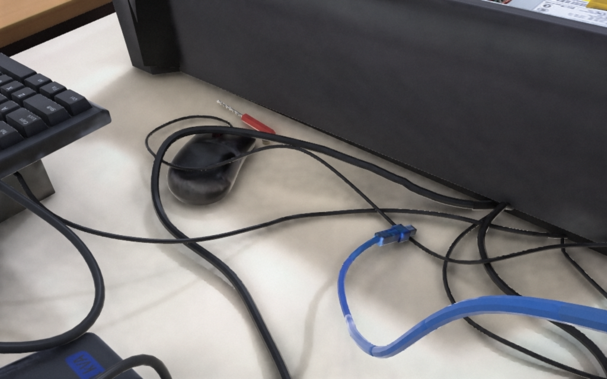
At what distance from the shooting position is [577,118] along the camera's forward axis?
0.426 meters

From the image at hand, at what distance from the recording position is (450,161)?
20.93 inches

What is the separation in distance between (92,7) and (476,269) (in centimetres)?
82.3

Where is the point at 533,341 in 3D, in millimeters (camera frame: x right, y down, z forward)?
(161, 107, 425)

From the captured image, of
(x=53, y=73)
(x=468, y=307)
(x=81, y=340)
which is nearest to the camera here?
(x=468, y=307)

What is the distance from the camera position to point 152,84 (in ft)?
2.463

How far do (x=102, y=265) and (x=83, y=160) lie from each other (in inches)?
6.48

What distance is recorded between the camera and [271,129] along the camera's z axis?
0.637m

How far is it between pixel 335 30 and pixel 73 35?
1.657 ft

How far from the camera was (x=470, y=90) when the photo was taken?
476 mm

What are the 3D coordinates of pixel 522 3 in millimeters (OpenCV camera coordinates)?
(166, -141, 458)

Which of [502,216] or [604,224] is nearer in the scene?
[604,224]

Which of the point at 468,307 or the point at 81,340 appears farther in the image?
the point at 81,340

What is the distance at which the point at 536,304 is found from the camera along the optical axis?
158mm

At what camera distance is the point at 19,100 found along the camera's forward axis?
47.0 cm

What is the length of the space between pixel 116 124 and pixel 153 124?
0.044 m

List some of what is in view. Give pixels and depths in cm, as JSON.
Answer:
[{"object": "blue network cable", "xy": [567, 312], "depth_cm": 14.8}, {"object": "black cable", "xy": [286, 140], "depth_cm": 56.5}]

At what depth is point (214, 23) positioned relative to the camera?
0.659m
